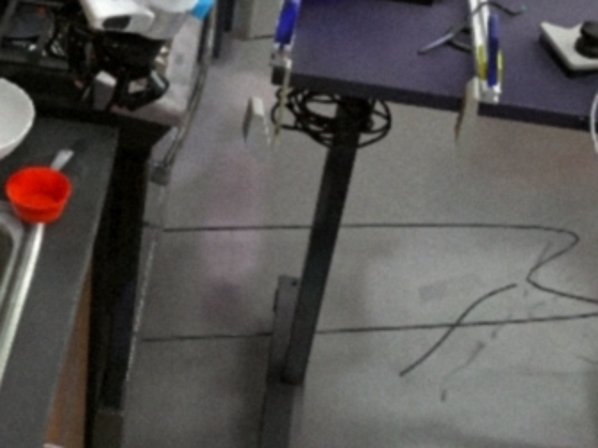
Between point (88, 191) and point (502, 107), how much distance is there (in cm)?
55.2

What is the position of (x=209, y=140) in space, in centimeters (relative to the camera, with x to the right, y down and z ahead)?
(-23.5, -22.1, 306.1)

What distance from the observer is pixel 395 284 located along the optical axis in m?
2.753

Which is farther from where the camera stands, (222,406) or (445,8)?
(222,406)

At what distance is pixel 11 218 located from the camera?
146.5cm

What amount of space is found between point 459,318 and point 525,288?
0.915 ft

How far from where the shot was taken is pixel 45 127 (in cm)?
161.5

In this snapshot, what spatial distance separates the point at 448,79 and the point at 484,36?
0.113 metres

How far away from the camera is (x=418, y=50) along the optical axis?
1.586 m

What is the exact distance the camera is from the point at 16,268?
1398mm

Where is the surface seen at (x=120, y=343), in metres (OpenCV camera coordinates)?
(-0.294, 0.197, 1.925)

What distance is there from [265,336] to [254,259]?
0.242 metres

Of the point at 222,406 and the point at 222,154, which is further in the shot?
the point at 222,154

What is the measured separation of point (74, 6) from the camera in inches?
70.93

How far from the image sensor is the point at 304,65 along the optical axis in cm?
152.1

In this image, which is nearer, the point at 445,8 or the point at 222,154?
the point at 445,8

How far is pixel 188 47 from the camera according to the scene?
173.4cm

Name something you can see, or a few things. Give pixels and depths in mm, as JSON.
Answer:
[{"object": "red cup", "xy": [25, 184], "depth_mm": 1492}]
